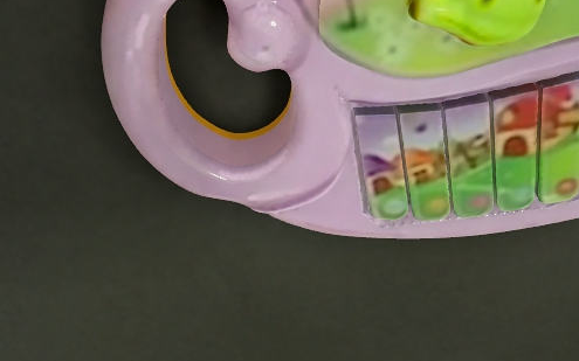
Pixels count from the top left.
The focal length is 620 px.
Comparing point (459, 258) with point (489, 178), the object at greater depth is point (459, 258).
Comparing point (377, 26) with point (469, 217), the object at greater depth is point (469, 217).
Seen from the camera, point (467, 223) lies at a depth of 18.7 centimeters.
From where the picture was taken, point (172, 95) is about 16.8 centimeters away.
